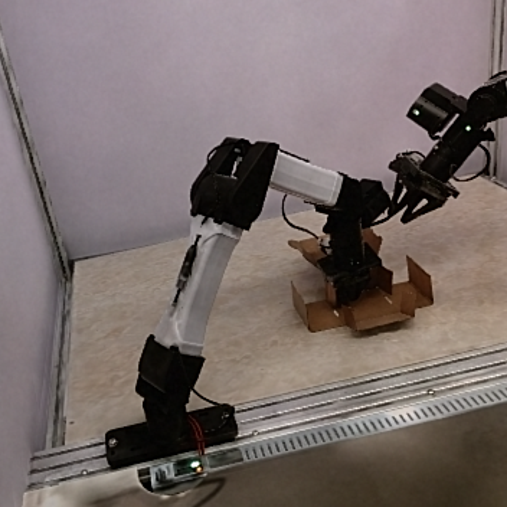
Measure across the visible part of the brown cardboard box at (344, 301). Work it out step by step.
Real size ≈ 25.1 cm
Edge pixels: (297, 312), (431, 282)
Size in pixels = √((431 − 297)² + (312 − 282)²) = 137 px
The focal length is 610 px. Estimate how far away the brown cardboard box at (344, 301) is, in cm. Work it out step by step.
Distance = focal length × real size / size in pixels = 610 × 25.1 / 137 = 111.8 cm
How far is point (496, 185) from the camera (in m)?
1.547
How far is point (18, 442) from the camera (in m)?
0.903
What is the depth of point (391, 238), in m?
1.389
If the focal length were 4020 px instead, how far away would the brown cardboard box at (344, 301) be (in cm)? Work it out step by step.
Distance = focal length × real size / size in pixels = 4020 × 25.1 / 137 = 736.5 cm
